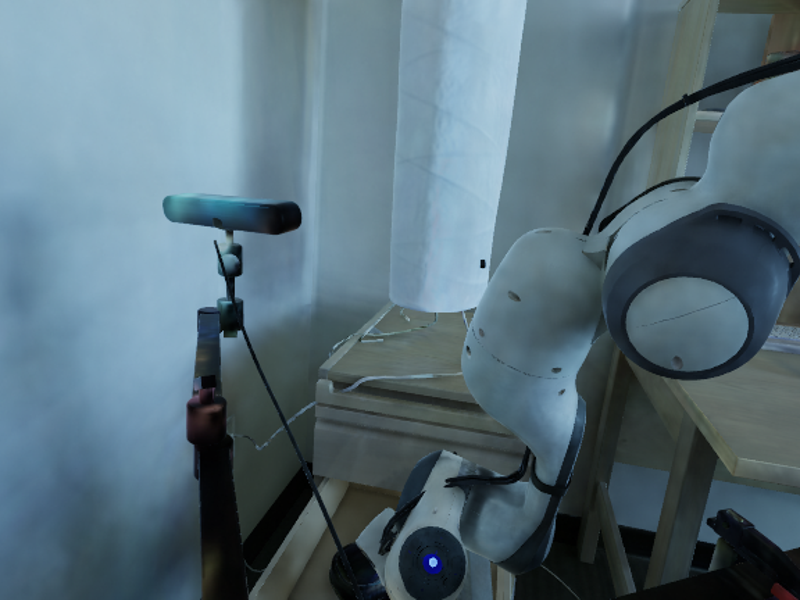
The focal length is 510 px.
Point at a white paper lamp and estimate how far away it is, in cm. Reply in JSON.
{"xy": [478, 56], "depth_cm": 89.7}
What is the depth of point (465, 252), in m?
0.983
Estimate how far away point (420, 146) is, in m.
0.941
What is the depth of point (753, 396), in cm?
85.5
